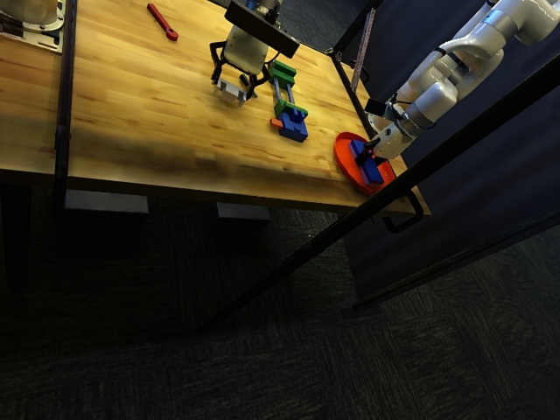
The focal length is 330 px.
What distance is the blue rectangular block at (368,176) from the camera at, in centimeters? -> 100.6
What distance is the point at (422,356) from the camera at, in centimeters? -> 188.6
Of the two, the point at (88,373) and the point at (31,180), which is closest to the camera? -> point at (31,180)
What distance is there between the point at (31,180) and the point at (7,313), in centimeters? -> 74.0
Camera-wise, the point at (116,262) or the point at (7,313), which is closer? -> point at (7,313)
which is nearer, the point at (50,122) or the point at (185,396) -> point at (50,122)
